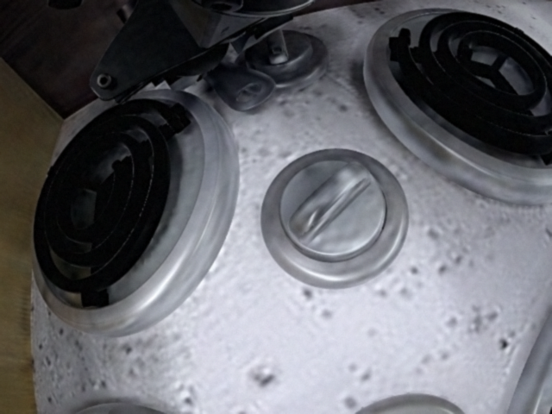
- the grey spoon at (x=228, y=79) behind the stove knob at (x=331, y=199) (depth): 0.054 metres.
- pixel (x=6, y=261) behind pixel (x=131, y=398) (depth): 0.022 metres.
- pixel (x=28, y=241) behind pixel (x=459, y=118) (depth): 0.043 metres.
